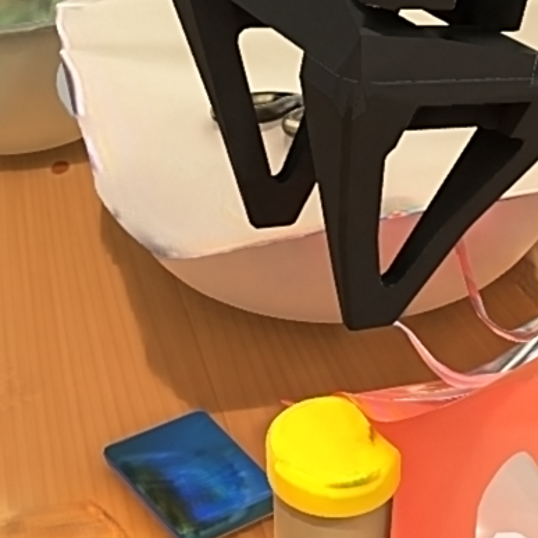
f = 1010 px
In this picture, how far from the camera is the yellow-lidded jar seen at (337, 463)?
Answer: 31.8 centimeters
narrower than 2 centimeters, the yellow-lidded jar seen at (337, 463)? Reply YES or NO.
Answer: NO
What distance separates the flat dark blue packet seen at (213, 471) from the yellow-lidded jar seen at (337, 463)?
Answer: 8.4 centimeters
What's the camera depth reading for the flat dark blue packet seen at (213, 471)?
Answer: 39.0 centimeters
